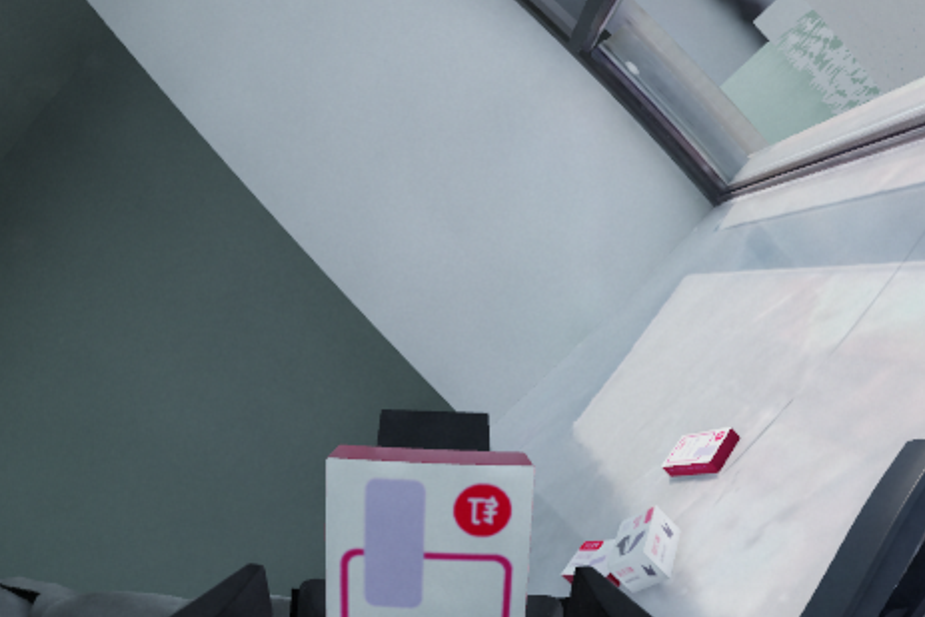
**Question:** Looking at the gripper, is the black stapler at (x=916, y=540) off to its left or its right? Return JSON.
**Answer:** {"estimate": "right"}

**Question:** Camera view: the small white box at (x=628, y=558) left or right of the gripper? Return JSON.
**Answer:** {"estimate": "right"}

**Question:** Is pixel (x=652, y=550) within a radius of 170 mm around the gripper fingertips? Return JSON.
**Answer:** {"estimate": false}

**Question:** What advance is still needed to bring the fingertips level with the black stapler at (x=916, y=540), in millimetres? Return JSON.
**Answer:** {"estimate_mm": 81}

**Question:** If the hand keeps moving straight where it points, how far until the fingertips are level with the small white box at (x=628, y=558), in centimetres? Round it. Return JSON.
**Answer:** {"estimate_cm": 25}

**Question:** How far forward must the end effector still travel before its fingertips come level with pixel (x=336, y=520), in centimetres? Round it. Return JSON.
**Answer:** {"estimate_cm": 1}

